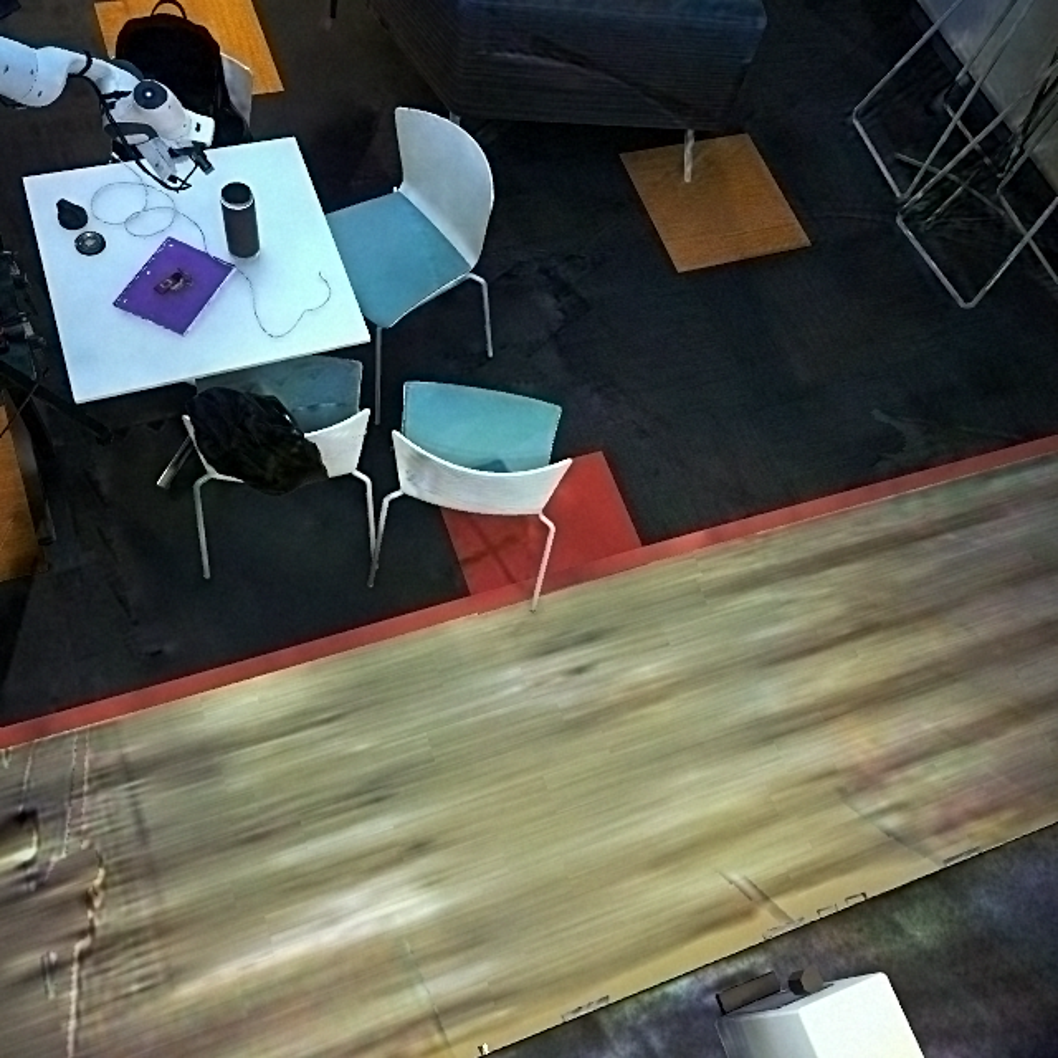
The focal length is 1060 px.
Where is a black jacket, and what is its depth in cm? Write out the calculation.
Location: (257, 455)
Endpoints: (209, 388), (292, 492)
Size in pixels = sqrt((292 - 209)^2 + (492 - 388)^2) = 133 px
Physical size: about 32.8 cm
Depth = focal length * physical size / size in pixels = 1060 * 32.8 / 133 = 261.4 cm
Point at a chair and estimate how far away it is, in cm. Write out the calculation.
Location: (503, 437)
Endpoints: (400, 483), (543, 506)
Size in pixels = sqrt((543 - 400)^2 + (506 - 483)^2) = 145 px
Physical size: about 39.4 cm
Depth = focal length * physical size / size in pixels = 1060 * 39.4 / 145 = 288.0 cm
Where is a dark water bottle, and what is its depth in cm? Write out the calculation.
Location: (242, 200)
Endpoints: (234, 181), (246, 260)
Size in pixels = sqrt((246 - 234)^2 + (260 - 181)^2) = 80 px
Physical size: about 21.4 cm
Depth = focal length * physical size / size in pixels = 1060 * 21.4 / 80 = 283.6 cm
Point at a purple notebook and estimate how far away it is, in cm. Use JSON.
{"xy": [171, 309], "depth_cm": 275.5}
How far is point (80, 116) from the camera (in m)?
3.97
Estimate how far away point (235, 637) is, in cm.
315.5
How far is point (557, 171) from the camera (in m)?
4.23
